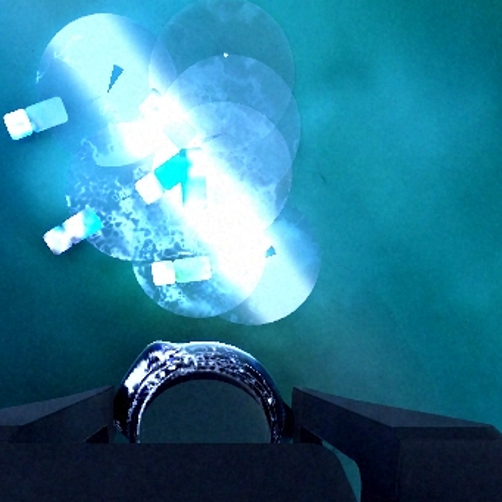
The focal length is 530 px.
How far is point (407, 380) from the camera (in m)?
0.19
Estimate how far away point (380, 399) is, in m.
0.19
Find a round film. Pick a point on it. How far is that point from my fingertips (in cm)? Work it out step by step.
Where the fingertips would meet: pixel (203, 405), depth ≈ 16.2 cm
Round film: pixel (252, 146), depth ≈ 16.2 cm
Forward = object depth - fingertip depth = 16.2 - 16.2 = 0.0 cm
Right of the fingertips ≈ 1.5 cm
Down from the fingertips ≈ -8.0 cm
Total distance = √(forward² + right² + down²) = √(0.0² + 1.5² + (-8.0)²) = 8.1 cm
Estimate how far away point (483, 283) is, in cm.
17.6
